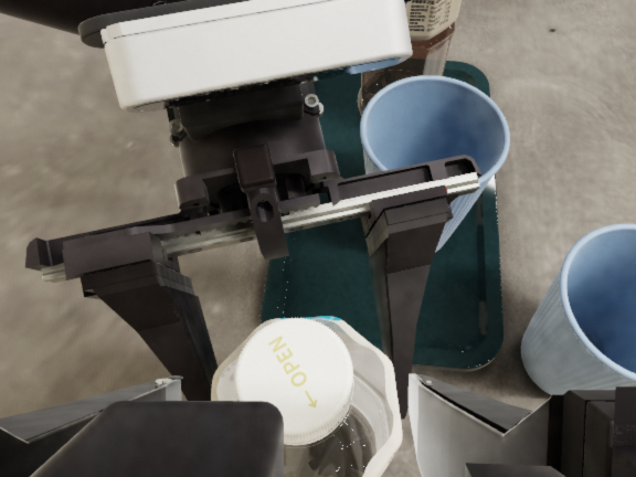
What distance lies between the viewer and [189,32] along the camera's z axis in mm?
125

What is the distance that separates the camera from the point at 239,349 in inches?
6.83

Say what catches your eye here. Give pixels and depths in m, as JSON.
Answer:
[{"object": "blue cup", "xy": [617, 334], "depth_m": 0.318}]

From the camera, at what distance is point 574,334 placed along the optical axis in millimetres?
237

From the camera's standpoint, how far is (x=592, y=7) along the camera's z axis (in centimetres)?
48.6

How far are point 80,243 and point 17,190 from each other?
28.1 cm

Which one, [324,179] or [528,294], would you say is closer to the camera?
[324,179]

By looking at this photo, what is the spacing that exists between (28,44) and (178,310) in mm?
425

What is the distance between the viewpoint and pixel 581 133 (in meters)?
0.419

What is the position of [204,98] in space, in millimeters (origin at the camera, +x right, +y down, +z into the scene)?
(-30, -37, 141)

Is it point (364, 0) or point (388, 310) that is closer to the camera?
point (364, 0)

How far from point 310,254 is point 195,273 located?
8.3 centimetres

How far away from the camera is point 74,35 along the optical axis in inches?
19.28

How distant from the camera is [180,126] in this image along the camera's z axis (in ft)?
0.621

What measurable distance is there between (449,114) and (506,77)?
16.6 cm

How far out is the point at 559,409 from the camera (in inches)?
2.35

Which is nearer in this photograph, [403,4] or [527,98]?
[403,4]

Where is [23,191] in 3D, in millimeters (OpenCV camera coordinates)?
(-227, -36, 412)
